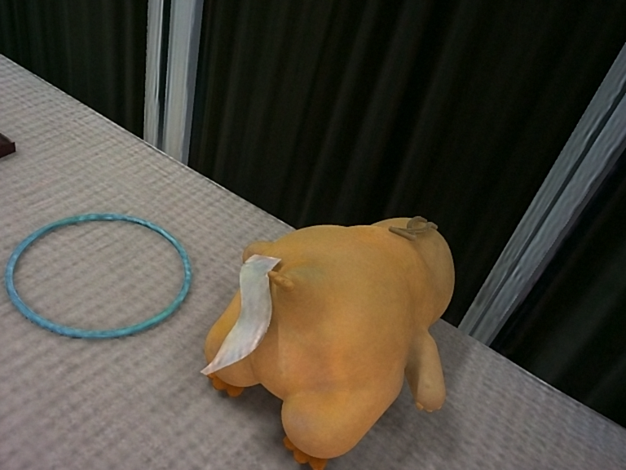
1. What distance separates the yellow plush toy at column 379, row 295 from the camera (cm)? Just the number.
31.4
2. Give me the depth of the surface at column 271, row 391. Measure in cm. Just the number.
32.8
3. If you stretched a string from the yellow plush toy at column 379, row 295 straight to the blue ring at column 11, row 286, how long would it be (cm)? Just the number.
25.5
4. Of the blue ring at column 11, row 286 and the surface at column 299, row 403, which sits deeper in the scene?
blue ring at column 11, row 286
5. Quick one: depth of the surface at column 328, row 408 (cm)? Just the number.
30.6
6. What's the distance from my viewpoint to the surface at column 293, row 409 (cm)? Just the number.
31.2
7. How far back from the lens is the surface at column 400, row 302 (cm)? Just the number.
32.5
